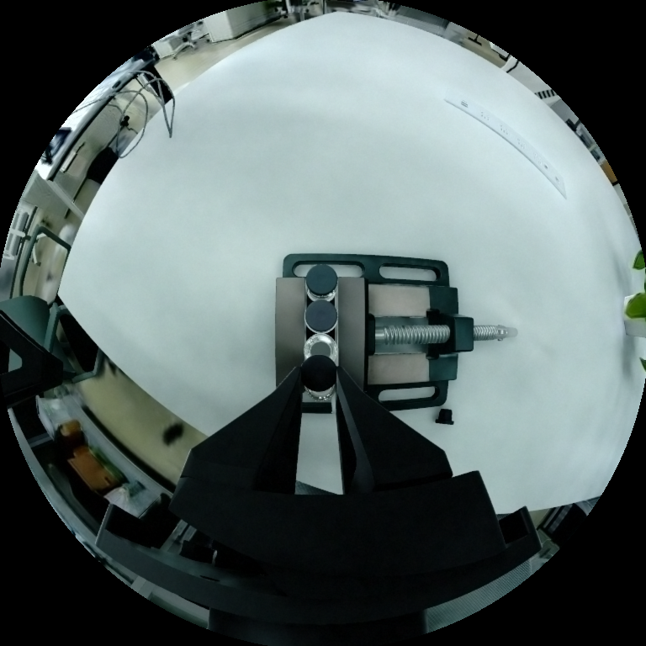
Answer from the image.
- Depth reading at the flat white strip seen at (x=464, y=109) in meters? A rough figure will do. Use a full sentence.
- From the viewpoint of this photo, the flat white strip seen at (x=464, y=109) is 0.19 m away.
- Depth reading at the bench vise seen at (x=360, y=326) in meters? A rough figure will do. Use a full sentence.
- From the viewpoint of this photo, the bench vise seen at (x=360, y=326) is 0.15 m away.
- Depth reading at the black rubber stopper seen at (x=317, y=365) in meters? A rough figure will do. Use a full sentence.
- From the viewpoint of this photo, the black rubber stopper seen at (x=317, y=365) is 0.11 m away.
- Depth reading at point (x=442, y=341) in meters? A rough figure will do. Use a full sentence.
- From the viewpoint of this photo, point (x=442, y=341) is 0.15 m away.
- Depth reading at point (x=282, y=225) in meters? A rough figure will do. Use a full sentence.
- From the viewpoint of this photo, point (x=282, y=225) is 0.19 m away.
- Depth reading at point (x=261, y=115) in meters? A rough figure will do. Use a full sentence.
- From the viewpoint of this photo, point (x=261, y=115) is 0.19 m away.
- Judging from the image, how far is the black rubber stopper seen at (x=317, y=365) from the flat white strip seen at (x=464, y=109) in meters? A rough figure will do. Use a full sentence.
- The distance separating the black rubber stopper seen at (x=317, y=365) and the flat white strip seen at (x=464, y=109) is roughly 0.44 m.
